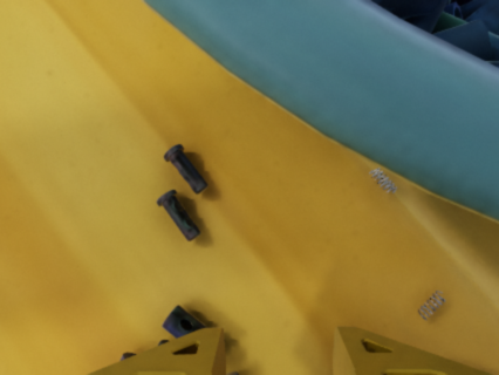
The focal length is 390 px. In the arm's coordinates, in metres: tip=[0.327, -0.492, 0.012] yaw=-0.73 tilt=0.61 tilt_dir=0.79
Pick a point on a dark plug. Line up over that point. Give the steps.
Dark plug: pixel (191, 178)
Spot straight below the gripper: (271, 317)
Offset right in the picture ≈ -0.025 m
Offset up in the picture ≈ 0.045 m
Picture right, in the arm's axes = (cos(yaw), sin(yaw)) = (cos(-0.73), sin(-0.73)) = (0.745, -0.667)
Picture up, in the arm's axes = (-sin(yaw), cos(yaw)) = (0.667, 0.745)
Move = offset right × picture right + offset up × picture up = -0.025 × (0.745, -0.667) + 0.045 × (0.667, 0.745) = (0.011, 0.050) m
Target = tip + move = (0.327, -0.492) + (0.011, 0.050) = (0.338, -0.442) m
Length of the move = √(0.011² + 0.050²) = 0.051 m
Already lined up (within 0.02 m)? 0.051 ≥ 0.02, so no
